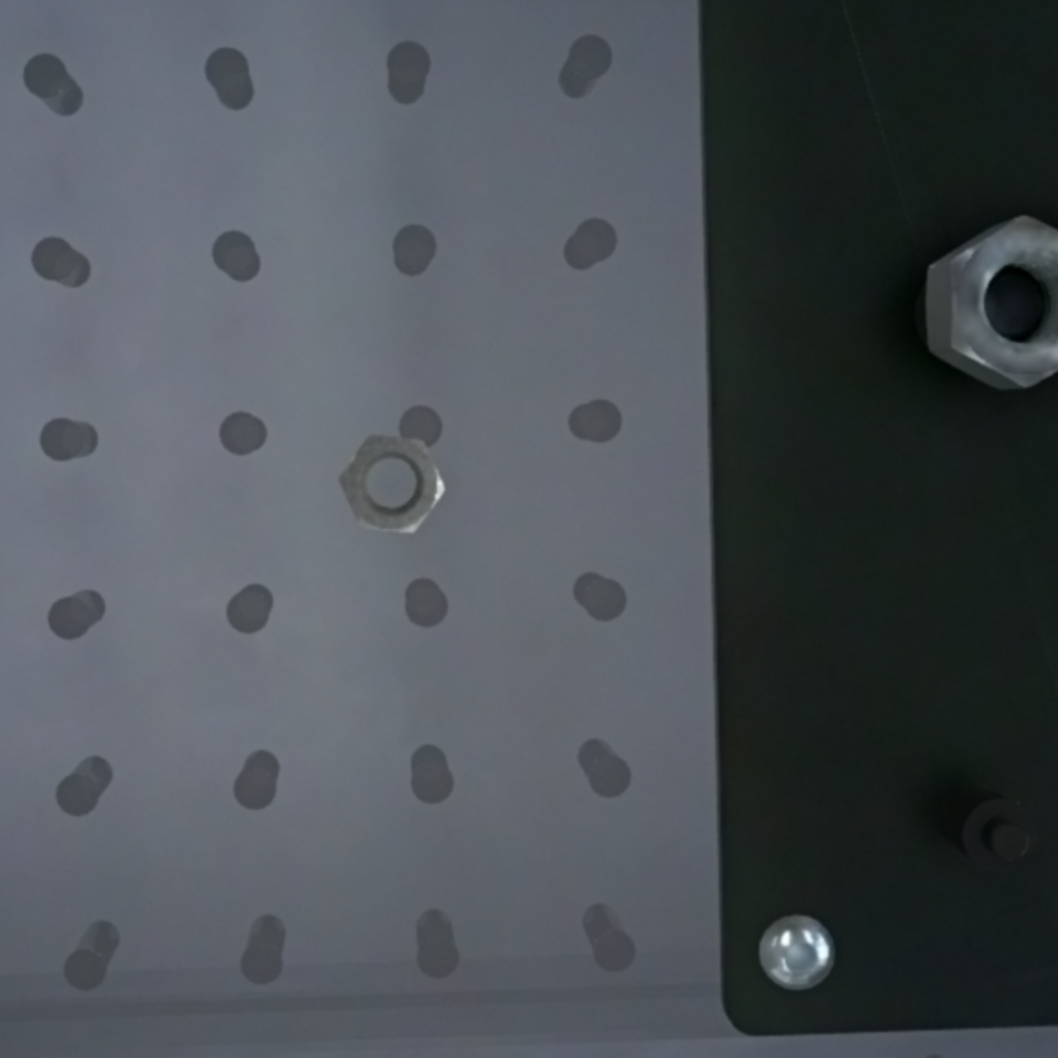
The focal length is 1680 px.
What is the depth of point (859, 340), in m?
0.23
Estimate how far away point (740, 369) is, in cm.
23.0
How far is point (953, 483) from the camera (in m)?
0.23
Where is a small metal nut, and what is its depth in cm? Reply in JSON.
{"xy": [415, 459], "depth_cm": 22.7}
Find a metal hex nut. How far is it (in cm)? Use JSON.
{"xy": [964, 282], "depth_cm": 20.8}
